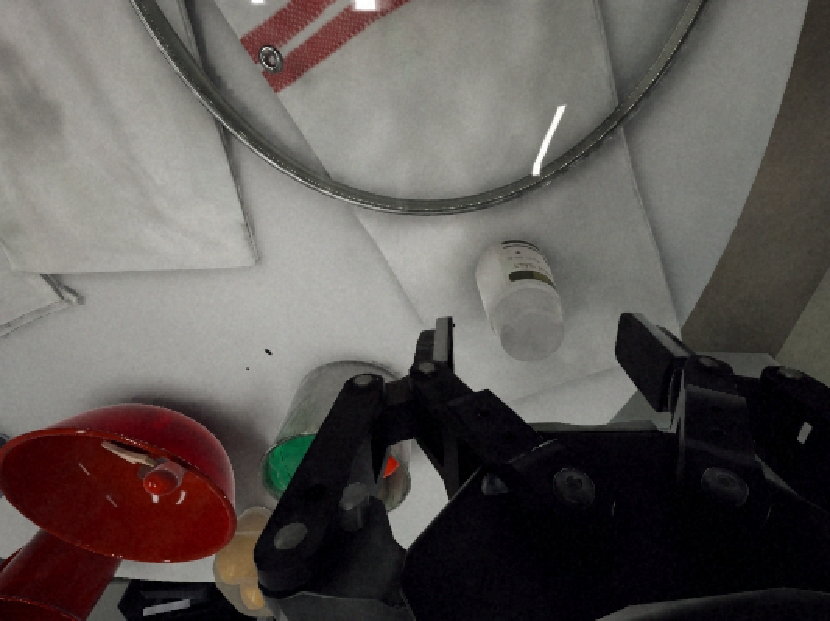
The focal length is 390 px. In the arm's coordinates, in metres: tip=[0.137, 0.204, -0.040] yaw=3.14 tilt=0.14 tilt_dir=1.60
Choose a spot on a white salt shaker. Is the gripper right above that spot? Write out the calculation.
White salt shaker: pixel (520, 262)
Spot straight below the gripper: (528, 322)
Gap right in the picture ~ 0.002 m
Gap up in the picture ~ 0.011 m
Picture right, in the arm's axes = (cos(yaw), sin(yaw)) = (cos(3.14), sin(3.14)) = (-1.000, 0.002)
Picture up, in the arm's axes = (-sin(yaw), cos(yaw)) = (-0.002, -1.000)
Move = gap right * picture right + gap up * picture up = 0.002 * (-1.000, 0.002) + 0.011 * (-0.002, -1.000) = (-0.002, -0.011) m
Goal = tip + move = (0.137, 0.204) + (-0.002, -0.011) = (0.135, 0.193) m
Distance to move = sqrt((-0.002)**2 + (-0.011)**2) = 0.011 m
Lined up (within 0.02 m)? 0.011 < 0.02, so yes
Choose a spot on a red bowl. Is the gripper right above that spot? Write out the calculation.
Red bowl: pixel (70, 503)
Spot straight below the gripper: (528, 322)
Gap right in the picture ~ -0.342 m
Gap up in the picture ~ -0.190 m
Picture right, in the arm's axes = (cos(yaw), sin(yaw)) = (cos(3.14), sin(3.14)) = (-1.000, 0.002)
Picture up, in the arm's axes = (-sin(yaw), cos(yaw)) = (-0.002, -1.000)
Move = gap right * picture right + gap up * picture up = -0.342 * (-1.000, 0.002) + (-0.190) * (-0.002, -1.000) = (0.342, 0.189) m
Goal = tip + move = (0.137, 0.204) + (0.342, 0.189) = (0.479, 0.393) m
Distance to move = sqrt(0.342**2 + 0.189**2) = 0.391 m
Lined up (within 0.02 m)? 0.391 >= 0.02, so no
